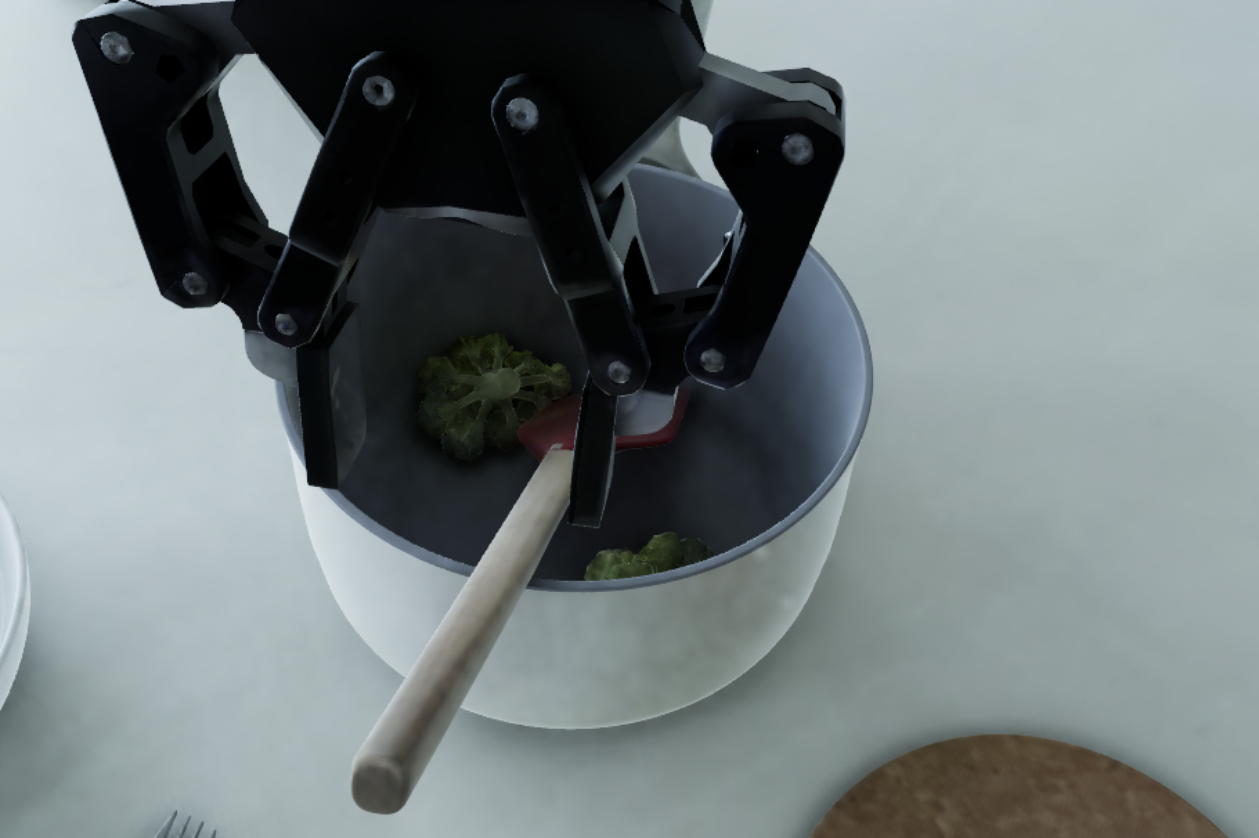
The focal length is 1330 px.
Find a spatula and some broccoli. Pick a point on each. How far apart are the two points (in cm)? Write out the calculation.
Spatula: pixel (419, 696), depth ~ 28.9 cm
Broccoli: pixel (471, 378), depth ~ 54.7 cm
Difference across the image ~ 8.3 cm
Depth difference = 54.7 - 28.9 = 25.8 cm
Total distance = sqrt(difference across the image**2 + depth difference**2) = sqrt(8.3**2 + 25.8**2) = 27.1 cm
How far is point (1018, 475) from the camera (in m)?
0.59
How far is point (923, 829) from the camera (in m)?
0.47
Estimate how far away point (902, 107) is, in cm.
76.0
